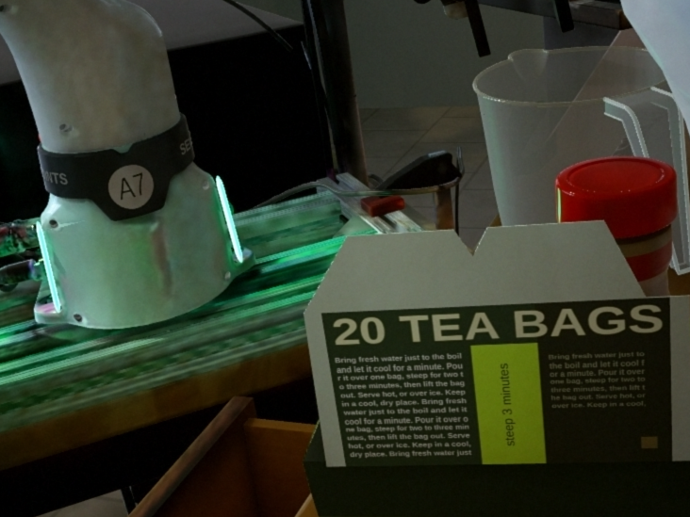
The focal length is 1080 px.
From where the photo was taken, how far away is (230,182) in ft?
3.840

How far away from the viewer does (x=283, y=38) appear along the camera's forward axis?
1147mm

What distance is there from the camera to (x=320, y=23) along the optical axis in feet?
3.534

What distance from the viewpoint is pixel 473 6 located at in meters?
0.598

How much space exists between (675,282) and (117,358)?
41.6cm

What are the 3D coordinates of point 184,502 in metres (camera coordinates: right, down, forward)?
(-0.111, 0.169, 0.750)

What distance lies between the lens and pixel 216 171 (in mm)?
1160

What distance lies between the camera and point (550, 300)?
1.137 feet

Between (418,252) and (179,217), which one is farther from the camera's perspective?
(179,217)

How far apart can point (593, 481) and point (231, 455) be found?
1.552ft

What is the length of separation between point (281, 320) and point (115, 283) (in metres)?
0.133

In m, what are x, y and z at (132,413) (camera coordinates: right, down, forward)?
(-0.167, 0.122, 0.850)

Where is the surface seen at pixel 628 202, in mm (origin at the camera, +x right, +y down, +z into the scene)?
(120, -24, 461)

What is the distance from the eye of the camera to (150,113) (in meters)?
0.814

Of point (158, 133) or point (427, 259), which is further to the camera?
point (158, 133)

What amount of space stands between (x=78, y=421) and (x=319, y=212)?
33.9 centimetres

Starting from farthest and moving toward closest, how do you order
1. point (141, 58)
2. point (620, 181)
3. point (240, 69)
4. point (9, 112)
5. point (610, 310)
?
point (240, 69)
point (9, 112)
point (141, 58)
point (620, 181)
point (610, 310)

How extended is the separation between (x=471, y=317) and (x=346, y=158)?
0.809m

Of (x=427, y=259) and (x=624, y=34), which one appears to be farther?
(x=624, y=34)

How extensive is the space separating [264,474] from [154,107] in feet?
0.959

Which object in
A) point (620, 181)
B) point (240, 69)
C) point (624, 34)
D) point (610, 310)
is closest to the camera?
point (610, 310)

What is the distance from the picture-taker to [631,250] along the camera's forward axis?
0.472 meters

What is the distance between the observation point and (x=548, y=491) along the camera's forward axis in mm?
380
